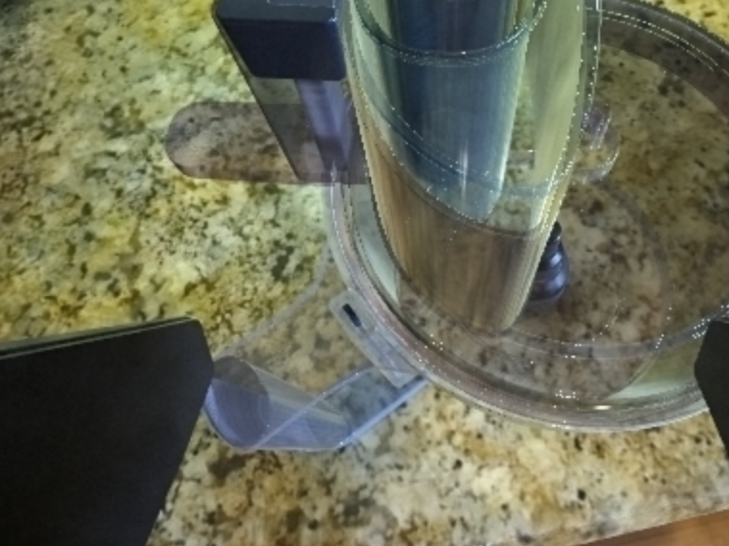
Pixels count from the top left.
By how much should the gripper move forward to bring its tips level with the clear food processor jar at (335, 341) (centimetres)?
8.7 cm
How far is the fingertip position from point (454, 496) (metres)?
0.271 m
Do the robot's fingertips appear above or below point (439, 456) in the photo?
above
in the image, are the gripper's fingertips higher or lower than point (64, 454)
higher
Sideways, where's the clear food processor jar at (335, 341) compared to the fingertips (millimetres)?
left by 39 mm
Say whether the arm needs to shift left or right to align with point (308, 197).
left
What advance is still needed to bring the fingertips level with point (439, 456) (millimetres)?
128 mm
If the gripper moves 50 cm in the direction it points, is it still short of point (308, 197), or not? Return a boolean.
false
